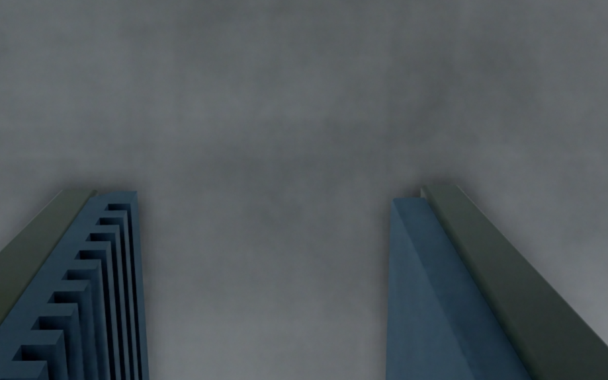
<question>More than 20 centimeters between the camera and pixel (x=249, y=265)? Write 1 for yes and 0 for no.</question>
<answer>0</answer>
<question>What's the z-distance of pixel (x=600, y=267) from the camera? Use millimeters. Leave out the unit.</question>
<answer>109</answer>
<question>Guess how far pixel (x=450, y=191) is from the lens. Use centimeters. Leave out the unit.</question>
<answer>7.9</answer>
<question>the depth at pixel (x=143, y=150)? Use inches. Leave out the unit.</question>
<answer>4.0</answer>
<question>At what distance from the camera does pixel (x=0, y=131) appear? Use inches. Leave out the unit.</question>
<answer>4.0</answer>
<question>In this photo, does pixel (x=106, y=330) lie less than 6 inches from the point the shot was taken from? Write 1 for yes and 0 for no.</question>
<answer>1</answer>
